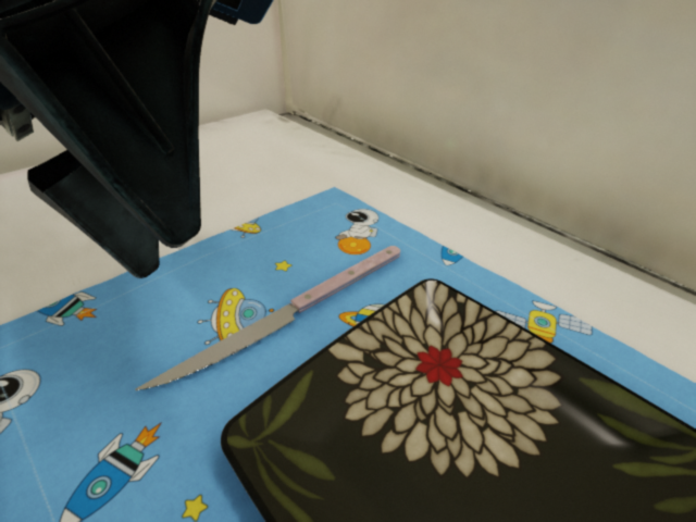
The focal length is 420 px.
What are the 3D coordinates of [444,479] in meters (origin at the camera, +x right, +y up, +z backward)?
(0.051, -0.115, -0.221)

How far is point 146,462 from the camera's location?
0.759ft

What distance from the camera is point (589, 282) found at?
36.8 cm

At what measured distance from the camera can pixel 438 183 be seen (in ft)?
1.76

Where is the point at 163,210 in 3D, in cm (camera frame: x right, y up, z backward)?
(-6.6, 1.8, -15.1)

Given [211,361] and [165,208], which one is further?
[211,361]

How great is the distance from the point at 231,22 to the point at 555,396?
30.2 centimetres

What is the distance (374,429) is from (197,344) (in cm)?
13.9

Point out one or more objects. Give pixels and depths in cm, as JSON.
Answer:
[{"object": "knife", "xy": [342, 283], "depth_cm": 34.4}]

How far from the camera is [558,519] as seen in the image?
20.8 cm

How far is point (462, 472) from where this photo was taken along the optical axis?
0.23m

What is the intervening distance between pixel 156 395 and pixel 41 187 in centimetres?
13.6

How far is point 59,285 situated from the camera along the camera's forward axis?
34.6 cm

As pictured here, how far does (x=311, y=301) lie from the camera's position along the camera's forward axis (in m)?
0.33

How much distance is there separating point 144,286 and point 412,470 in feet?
0.82

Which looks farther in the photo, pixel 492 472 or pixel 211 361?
pixel 211 361

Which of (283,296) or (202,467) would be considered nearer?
(202,467)

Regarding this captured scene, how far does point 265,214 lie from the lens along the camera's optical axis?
0.43 meters
